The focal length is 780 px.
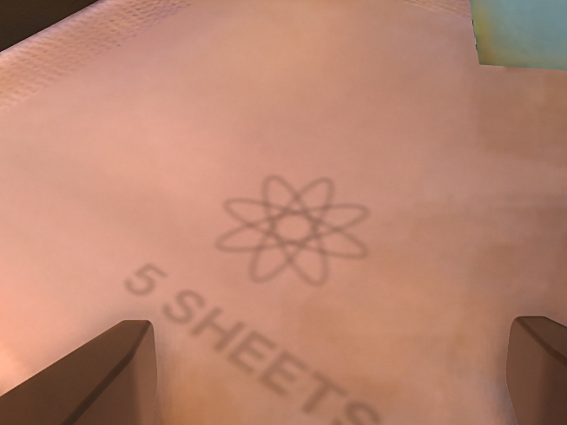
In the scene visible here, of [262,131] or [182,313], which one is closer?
[182,313]

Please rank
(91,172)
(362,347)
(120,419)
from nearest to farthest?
(120,419) → (362,347) → (91,172)

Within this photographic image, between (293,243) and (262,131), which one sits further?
(262,131)

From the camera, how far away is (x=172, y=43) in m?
0.182

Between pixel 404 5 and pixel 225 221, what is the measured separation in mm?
83

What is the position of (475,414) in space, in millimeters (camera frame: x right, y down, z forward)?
(28, 30, 114)

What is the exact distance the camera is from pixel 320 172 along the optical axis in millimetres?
151

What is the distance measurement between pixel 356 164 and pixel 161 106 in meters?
0.044

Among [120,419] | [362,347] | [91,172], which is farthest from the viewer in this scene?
[91,172]

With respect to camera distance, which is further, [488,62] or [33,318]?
[33,318]

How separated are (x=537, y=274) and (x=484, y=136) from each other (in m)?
0.036

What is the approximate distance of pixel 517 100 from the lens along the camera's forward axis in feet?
0.544

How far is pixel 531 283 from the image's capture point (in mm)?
132

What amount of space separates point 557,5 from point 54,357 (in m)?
0.089

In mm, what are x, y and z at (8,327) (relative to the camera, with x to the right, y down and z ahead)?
(-46, 19, 128)

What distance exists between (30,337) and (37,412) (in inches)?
2.14

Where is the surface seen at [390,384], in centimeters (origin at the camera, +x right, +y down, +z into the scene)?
(1.6, 2.6, 11.7)

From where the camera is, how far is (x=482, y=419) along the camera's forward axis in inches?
4.45

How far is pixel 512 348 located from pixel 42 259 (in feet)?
0.265

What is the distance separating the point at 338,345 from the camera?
122mm

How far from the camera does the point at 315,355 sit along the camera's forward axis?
121 mm

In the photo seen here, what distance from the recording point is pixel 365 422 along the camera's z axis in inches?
4.43

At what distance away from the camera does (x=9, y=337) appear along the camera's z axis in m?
0.127
